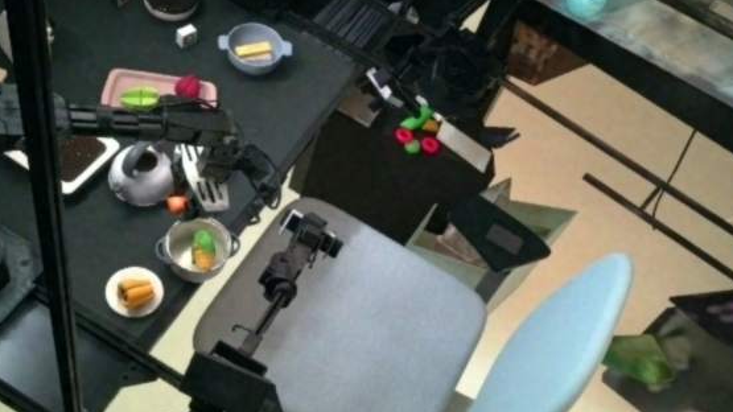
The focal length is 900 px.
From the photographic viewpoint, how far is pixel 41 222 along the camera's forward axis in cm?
87.7

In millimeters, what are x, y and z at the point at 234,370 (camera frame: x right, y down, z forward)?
(-168, 209, 1134)

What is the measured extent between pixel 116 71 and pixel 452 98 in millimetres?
708

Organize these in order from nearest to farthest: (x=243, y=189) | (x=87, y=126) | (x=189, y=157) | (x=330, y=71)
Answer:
(x=87, y=126), (x=189, y=157), (x=243, y=189), (x=330, y=71)

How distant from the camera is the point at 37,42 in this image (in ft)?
2.23

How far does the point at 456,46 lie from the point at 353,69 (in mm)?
316

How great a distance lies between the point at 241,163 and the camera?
1.47 meters

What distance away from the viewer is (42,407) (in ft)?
4.67

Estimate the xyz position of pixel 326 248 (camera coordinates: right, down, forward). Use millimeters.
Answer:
(-64, 69, 1454)

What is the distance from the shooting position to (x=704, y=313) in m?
2.71

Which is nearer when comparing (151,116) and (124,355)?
(151,116)

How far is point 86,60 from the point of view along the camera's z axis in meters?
1.84

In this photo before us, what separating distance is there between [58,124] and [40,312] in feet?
1.46

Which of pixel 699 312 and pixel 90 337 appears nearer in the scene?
pixel 90 337

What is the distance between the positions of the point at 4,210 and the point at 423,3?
3.400 ft

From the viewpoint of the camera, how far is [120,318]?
1.55 m

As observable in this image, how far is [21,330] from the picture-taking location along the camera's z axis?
59.23 inches
